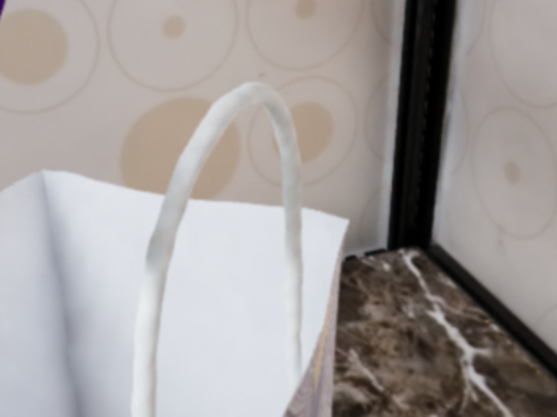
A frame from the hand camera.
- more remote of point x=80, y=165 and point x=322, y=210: point x=322, y=210
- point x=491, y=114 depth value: 68.3 cm
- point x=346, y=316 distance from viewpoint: 66.3 cm
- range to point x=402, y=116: 74.2 cm
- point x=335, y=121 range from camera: 73.7 cm
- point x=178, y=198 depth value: 13.2 cm
